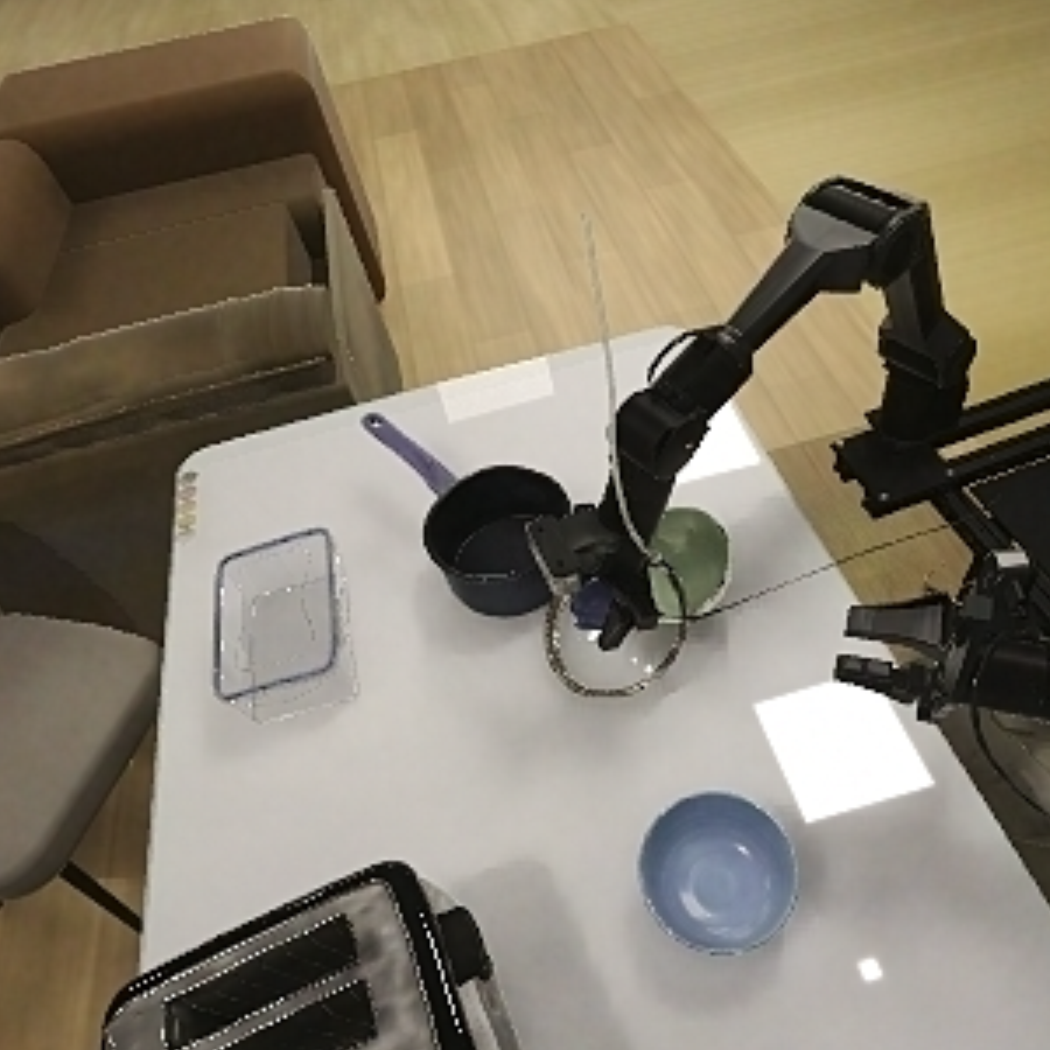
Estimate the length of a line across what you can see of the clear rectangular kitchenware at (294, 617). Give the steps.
Real size ~ 14.5 cm
Edge pixels: (213, 617), (350, 617)
Size in pixels = 350 - 213 = 137 px
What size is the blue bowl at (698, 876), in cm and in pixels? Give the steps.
Real size ~ 13.5 cm
Edge pixels: (637, 873), (798, 873)
Size in pixels = 798 - 637 = 161 px
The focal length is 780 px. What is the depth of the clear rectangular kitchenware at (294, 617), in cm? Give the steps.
Distance from the camera = focal length * real size / size in pixels = 780 * 14.5 / 137 = 82.6 cm
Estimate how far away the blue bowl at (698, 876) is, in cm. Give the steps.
Distance from the camera = focal length * real size / size in pixels = 780 * 13.5 / 161 = 65.4 cm
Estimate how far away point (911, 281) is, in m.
0.752
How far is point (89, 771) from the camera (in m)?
1.155
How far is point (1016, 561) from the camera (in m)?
0.585
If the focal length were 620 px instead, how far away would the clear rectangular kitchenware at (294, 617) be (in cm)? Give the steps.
Distance from the camera = focal length * real size / size in pixels = 620 * 14.5 / 137 = 65.6 cm
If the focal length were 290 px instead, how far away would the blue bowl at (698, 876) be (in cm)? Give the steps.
Distance from the camera = focal length * real size / size in pixels = 290 * 13.5 / 161 = 24.3 cm
